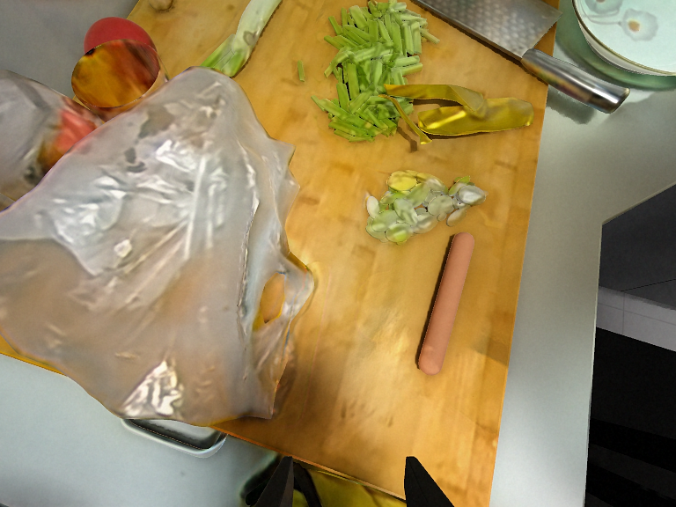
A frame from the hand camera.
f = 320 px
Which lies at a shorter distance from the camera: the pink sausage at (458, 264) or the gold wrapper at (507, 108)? pink sausage
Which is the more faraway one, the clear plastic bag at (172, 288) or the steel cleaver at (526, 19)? steel cleaver
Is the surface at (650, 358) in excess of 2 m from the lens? no
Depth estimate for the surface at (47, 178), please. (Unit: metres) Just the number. 0.210
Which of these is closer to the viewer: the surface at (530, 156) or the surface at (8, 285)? surface at (8, 285)
